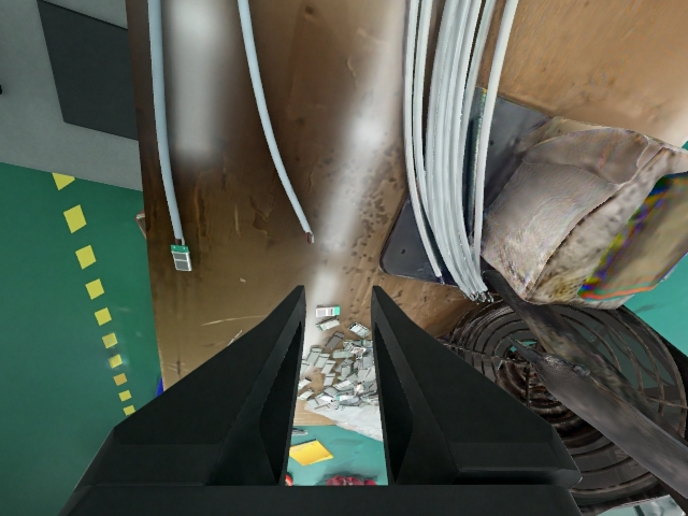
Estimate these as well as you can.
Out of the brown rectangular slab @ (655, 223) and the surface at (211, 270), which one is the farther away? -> the surface at (211, 270)
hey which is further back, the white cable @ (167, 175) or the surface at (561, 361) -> the white cable @ (167, 175)
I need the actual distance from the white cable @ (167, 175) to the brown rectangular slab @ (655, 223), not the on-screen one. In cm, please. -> about 20.1 cm
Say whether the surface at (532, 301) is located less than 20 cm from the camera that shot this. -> yes
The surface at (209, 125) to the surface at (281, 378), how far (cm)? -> about 10.9 cm
